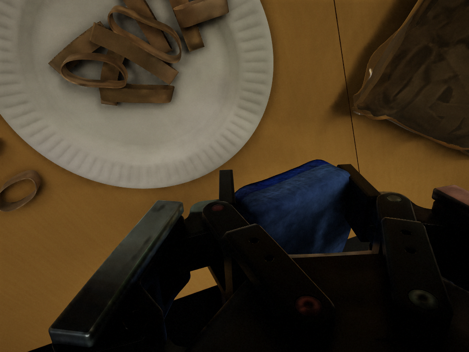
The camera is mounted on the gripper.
The distance separating the rubber band at x=155, y=68 from the fingertips is 6.0 inches.
